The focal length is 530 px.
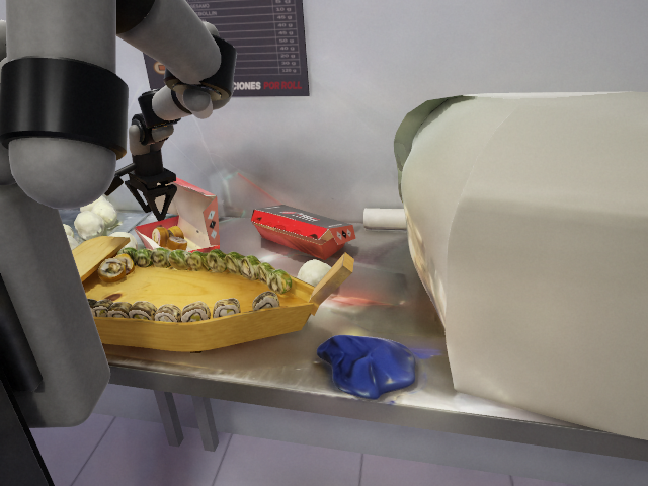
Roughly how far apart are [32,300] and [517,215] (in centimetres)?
51.3

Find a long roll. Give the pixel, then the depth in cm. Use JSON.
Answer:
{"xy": [379, 219], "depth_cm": 121.3}

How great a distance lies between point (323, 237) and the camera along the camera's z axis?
3.957 feet

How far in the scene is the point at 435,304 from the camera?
825mm

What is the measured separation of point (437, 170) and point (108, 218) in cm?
90.7

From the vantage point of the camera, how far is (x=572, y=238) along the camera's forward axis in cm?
58.0

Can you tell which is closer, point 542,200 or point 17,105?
point 17,105

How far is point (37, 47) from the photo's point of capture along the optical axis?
40.0 centimetres

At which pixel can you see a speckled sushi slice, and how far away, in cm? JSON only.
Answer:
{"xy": [199, 313], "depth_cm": 81.3}

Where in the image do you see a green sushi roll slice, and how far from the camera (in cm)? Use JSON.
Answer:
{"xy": [276, 286], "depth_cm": 89.7}

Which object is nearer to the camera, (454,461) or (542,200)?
(542,200)

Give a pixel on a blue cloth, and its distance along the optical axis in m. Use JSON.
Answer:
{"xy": [368, 365], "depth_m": 0.762}

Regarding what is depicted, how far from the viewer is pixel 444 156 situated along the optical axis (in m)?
0.735

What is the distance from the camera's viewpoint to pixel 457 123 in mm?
764

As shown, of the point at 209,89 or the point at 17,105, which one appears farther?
the point at 209,89

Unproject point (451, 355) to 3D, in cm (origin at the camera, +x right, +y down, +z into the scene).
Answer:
(17.5, 15.5, 72.5)

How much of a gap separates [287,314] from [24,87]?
52.5 cm

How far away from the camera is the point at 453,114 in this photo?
0.807 metres

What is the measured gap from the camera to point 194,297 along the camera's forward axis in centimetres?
91.4

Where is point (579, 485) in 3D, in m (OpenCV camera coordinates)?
(0.740, 0.702, 1.527)

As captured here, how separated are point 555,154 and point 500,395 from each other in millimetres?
335
